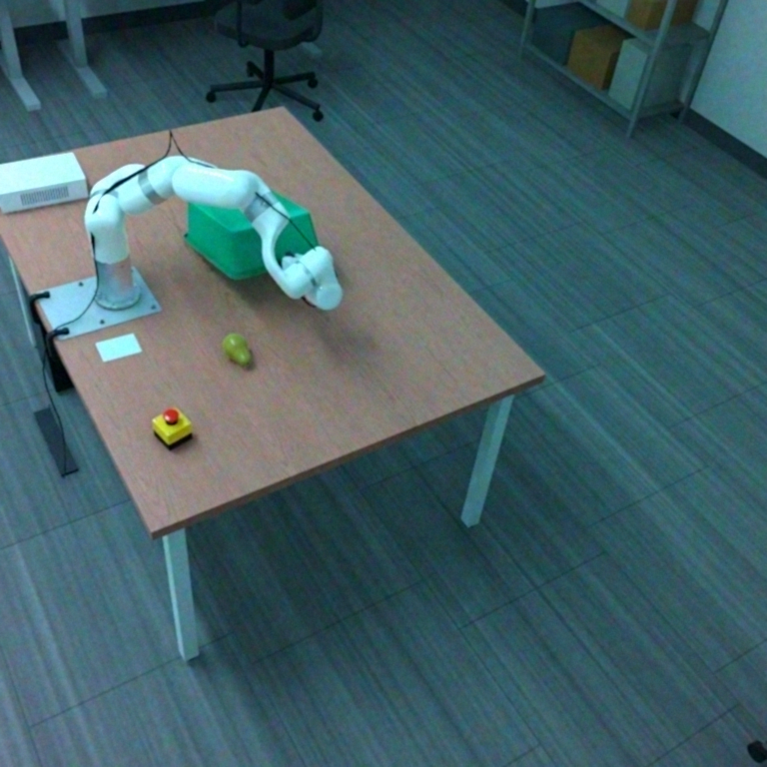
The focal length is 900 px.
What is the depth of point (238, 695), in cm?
252.0
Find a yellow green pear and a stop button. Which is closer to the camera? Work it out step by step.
Yellow green pear: pixel (235, 342), depth ≈ 236.8 cm
Stop button: pixel (167, 433), depth ≈ 213.0 cm
Depths: 213.0 < 236.8
Answer: stop button
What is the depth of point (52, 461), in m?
3.04
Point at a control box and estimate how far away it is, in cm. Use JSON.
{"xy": [19, 181], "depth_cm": 276.6}
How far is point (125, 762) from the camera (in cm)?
236.4
